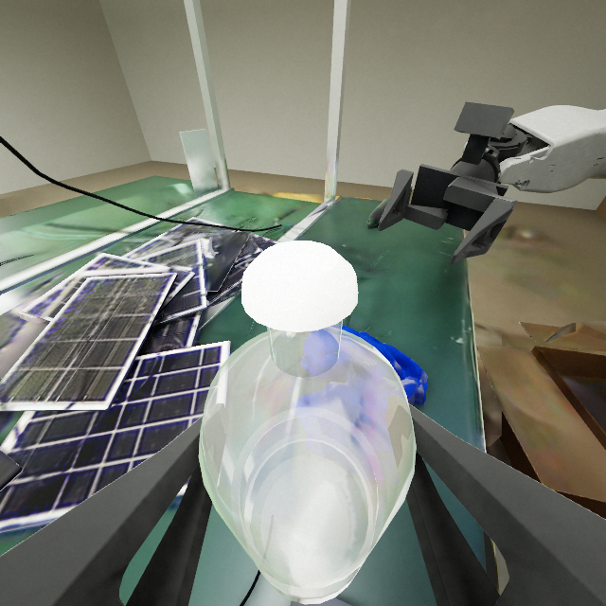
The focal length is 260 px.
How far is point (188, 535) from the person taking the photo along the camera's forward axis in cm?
8.0

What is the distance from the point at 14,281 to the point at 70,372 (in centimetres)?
36.9

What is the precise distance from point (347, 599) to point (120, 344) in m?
0.365

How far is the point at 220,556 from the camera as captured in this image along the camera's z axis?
21.3 centimetres

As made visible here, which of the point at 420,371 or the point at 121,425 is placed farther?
the point at 420,371

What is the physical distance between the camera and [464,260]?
1.930ft

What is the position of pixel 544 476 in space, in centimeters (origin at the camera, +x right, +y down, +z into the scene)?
(51.2, 36.7, 54.8)

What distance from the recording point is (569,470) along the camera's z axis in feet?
1.853

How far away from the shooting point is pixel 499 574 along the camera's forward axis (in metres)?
0.578

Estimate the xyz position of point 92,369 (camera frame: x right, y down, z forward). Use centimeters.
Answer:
(-26.9, 8.5, 33.1)

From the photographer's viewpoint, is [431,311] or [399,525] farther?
[431,311]

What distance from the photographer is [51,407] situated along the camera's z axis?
30.1 centimetres

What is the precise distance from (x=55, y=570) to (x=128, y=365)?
0.345 m

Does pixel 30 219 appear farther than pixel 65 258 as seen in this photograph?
Yes

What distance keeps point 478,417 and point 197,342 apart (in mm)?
387

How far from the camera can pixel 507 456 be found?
3.085 ft

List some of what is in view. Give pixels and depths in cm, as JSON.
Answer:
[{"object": "clear plastic bottle", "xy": [297, 443], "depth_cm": 5.7}, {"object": "solar panel", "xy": [130, 307], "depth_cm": 40.1}]

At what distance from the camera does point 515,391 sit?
0.708 m
